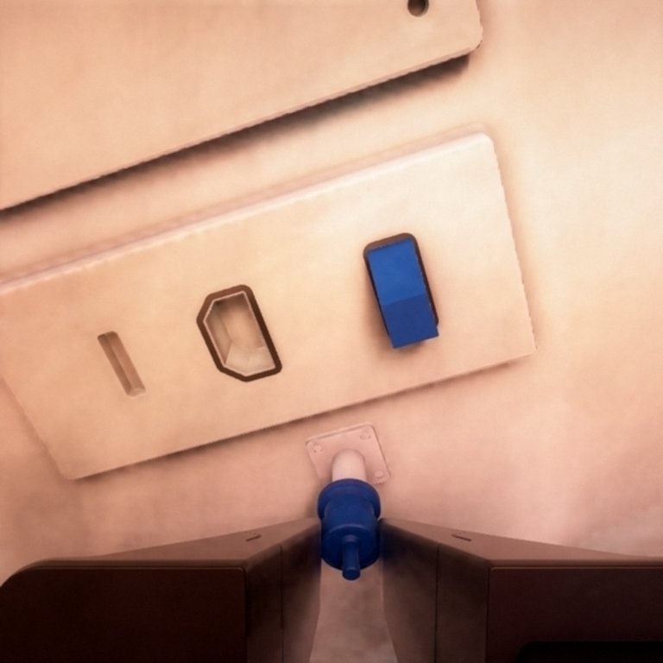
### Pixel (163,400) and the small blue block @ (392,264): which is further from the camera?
pixel (163,400)

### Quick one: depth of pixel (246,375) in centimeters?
15.2 centimetres

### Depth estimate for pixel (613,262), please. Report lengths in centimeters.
14.9 centimetres

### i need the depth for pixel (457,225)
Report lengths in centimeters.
13.7 centimetres

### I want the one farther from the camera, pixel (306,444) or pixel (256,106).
pixel (306,444)

